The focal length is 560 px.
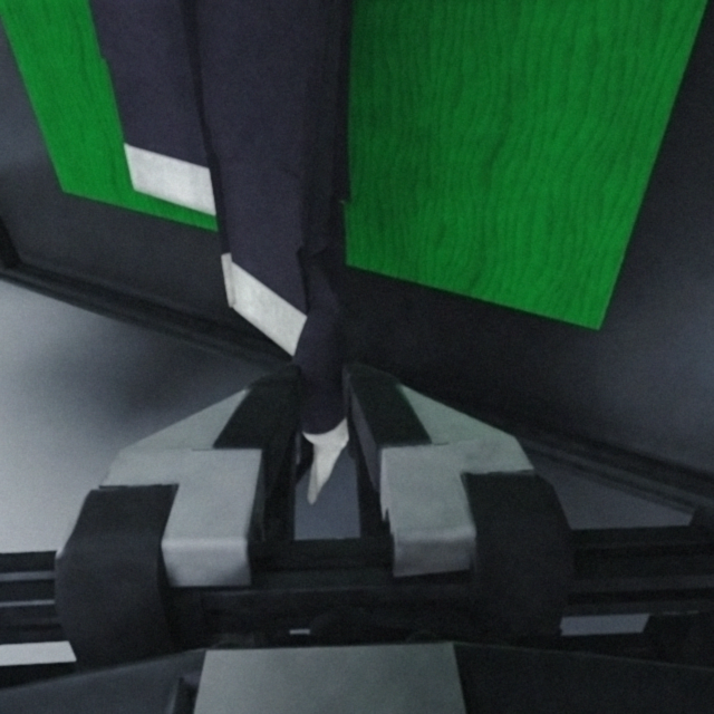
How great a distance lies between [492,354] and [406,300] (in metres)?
0.07

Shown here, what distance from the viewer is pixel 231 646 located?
0.06 metres

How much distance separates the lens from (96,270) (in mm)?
555

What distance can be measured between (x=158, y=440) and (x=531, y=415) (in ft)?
1.11

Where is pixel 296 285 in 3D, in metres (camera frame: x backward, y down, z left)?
(-0.218, -0.028, 0.024)

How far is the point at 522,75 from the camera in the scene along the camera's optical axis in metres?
0.21

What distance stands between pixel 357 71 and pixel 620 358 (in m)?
0.23

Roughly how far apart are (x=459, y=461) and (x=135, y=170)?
1.006 feet

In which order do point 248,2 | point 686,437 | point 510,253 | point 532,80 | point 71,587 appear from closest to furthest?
point 71,587 < point 248,2 < point 532,80 < point 510,253 < point 686,437

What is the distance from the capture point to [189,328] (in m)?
0.50

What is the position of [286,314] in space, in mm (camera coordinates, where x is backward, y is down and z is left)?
(-234, -18, 30)

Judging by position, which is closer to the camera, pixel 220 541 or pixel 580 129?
pixel 220 541

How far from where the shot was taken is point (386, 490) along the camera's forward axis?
0.300 feet

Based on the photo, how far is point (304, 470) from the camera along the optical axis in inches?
15.29

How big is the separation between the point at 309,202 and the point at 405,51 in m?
0.11

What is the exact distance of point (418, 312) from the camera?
1.286ft

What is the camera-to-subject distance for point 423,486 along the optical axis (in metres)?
0.09

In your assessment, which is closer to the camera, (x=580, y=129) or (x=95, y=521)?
(x=95, y=521)

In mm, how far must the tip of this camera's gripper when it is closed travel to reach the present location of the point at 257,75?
102

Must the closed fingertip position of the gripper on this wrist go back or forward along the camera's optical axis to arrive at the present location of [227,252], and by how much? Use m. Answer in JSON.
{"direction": "forward", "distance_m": 0.074}

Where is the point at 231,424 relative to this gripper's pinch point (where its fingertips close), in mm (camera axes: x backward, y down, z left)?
(64, 9, 14)

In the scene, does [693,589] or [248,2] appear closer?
[693,589]

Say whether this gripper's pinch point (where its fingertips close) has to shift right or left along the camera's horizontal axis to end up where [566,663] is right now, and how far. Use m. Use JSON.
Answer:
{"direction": "right", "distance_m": 0.033}

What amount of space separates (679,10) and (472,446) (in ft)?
0.57

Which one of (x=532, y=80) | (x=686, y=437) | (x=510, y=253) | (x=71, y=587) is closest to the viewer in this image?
(x=71, y=587)

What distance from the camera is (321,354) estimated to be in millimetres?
161

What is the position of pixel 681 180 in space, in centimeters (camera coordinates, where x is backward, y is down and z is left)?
(-26.9, -8.6, -15.7)
